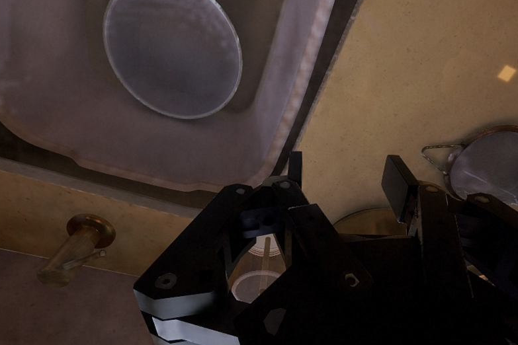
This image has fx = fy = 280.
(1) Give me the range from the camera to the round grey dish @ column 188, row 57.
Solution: 38.1 centimetres
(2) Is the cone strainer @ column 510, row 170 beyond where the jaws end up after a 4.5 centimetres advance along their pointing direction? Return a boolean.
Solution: true
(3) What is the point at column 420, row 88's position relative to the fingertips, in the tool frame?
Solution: right: 9.0 centimetres, up: 2.1 centimetres and forward: 12.5 centimetres
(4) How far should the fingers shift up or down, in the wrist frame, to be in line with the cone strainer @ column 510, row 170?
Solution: down: 4.6 centimetres
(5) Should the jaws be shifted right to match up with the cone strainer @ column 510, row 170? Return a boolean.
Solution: true
